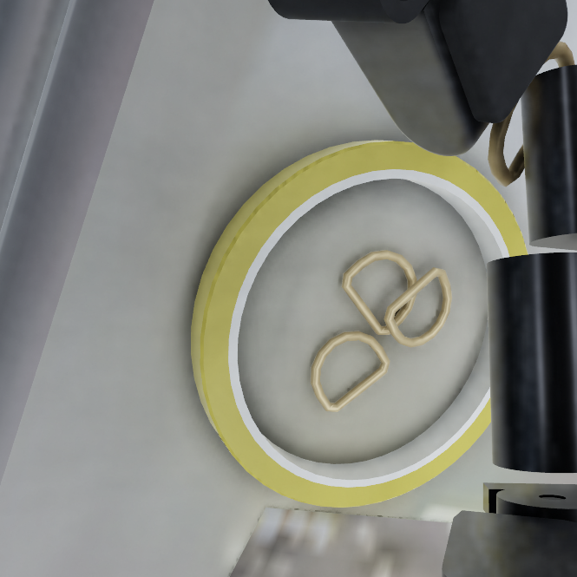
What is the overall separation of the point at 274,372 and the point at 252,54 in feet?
0.231

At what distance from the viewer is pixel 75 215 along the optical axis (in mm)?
132

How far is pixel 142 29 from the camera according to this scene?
12.9cm

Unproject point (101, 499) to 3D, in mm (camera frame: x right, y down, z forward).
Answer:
(-42, 47, 146)

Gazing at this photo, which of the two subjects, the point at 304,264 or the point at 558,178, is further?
the point at 304,264

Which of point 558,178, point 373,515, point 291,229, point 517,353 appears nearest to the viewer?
point 517,353

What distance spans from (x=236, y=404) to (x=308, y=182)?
50 millimetres

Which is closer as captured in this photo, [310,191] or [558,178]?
[558,178]

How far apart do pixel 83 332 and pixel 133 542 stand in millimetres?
52

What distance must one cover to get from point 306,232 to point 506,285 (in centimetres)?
8.6

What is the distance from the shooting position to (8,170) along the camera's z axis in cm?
16.1

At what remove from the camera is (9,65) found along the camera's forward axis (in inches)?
6.17

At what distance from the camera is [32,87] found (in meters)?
0.159

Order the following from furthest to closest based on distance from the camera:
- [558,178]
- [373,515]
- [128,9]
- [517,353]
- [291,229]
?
[373,515], [291,229], [128,9], [558,178], [517,353]

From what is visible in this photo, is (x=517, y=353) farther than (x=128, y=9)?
No

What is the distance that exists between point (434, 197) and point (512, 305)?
9.9 centimetres

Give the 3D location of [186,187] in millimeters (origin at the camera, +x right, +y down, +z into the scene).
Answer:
(-21, -21, 139)

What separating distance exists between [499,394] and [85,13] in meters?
0.106

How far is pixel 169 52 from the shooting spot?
0.132m

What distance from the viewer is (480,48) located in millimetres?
72

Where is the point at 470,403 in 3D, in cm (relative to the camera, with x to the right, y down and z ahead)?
(5.0, 3.2, 17.3)

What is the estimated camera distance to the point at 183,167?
138mm

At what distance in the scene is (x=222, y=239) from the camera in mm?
140
